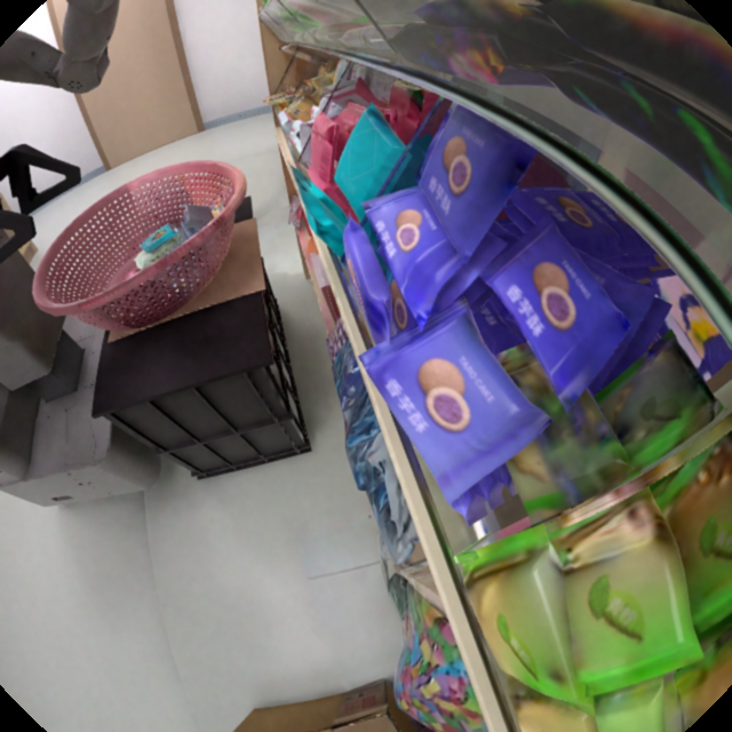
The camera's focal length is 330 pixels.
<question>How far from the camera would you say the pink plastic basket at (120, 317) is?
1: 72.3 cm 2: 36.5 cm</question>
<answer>2</answer>
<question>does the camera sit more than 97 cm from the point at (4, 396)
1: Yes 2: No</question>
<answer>2</answer>
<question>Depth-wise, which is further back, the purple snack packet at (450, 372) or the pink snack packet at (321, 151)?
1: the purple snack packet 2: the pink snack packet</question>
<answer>2</answer>
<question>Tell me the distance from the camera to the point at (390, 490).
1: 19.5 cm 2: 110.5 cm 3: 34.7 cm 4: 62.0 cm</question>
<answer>3</answer>
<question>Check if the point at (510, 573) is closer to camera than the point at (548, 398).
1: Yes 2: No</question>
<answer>1</answer>
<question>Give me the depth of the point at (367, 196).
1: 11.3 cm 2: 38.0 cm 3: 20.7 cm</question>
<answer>3</answer>
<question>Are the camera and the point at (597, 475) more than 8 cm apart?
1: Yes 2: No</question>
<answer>1</answer>
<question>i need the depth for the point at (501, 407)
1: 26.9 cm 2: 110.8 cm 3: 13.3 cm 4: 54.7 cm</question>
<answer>3</answer>
